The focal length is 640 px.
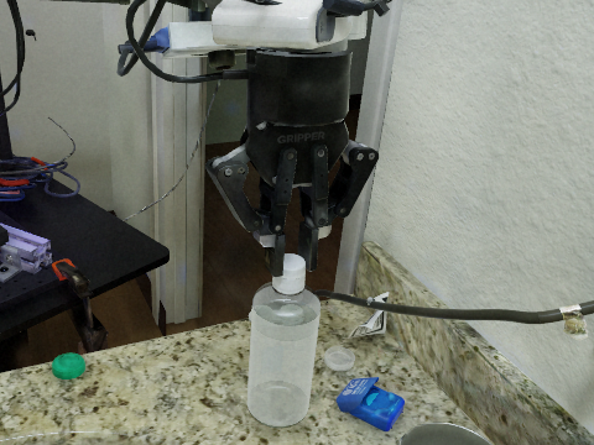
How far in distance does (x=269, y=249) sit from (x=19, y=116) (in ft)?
6.18

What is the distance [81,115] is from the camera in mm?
2202

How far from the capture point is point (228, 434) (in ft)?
1.92

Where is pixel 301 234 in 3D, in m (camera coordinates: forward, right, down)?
(0.518, 0.003, 0.010)

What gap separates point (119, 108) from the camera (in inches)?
81.30

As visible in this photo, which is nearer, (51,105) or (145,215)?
(145,215)

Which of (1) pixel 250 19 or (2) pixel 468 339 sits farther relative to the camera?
(2) pixel 468 339

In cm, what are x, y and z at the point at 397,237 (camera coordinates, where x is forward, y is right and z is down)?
(72.5, 11.3, 1.7)

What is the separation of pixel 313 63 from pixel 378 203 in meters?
0.35

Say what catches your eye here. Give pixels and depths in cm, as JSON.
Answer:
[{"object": "clear bottle", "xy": [292, 356], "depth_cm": 52.8}, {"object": "blue floss container", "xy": [376, 404], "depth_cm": 61.4}, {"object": "white printed paper", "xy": [373, 322], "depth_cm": 64.3}]

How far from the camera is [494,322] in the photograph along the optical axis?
607 mm

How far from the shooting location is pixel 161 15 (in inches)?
59.03

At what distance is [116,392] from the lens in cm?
61.6

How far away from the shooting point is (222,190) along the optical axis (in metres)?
0.46

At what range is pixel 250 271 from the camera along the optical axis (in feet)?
7.62

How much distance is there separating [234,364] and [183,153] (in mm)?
1155

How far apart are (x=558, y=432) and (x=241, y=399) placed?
28.2 centimetres

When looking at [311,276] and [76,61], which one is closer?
[76,61]
